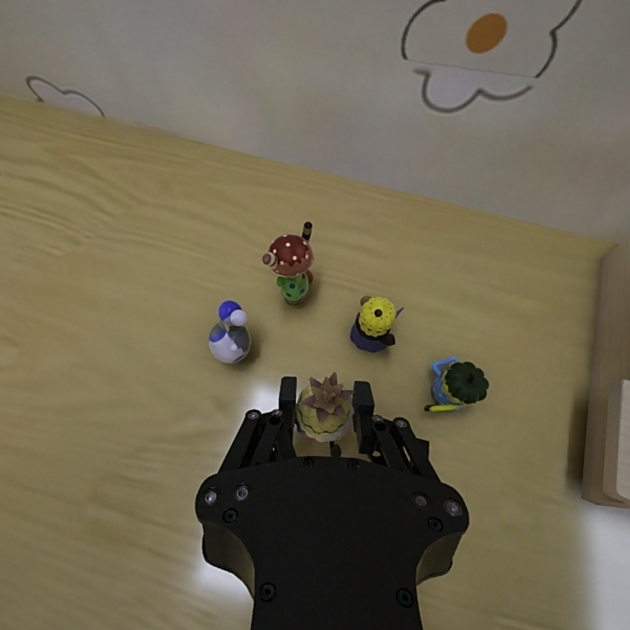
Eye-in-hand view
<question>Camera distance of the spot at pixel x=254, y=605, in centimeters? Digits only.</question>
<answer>8.8</answer>
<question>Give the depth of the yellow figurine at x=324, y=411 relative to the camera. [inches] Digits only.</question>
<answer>5.9</answer>
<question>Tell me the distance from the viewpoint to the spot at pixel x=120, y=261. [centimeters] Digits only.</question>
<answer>28.1</answer>
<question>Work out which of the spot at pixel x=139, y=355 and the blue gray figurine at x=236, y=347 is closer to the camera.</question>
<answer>blue gray figurine at x=236, y=347</answer>
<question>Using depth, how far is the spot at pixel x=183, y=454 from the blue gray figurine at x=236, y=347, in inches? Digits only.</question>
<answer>3.1</answer>
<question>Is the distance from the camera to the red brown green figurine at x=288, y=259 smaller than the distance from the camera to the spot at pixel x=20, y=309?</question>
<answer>Yes</answer>
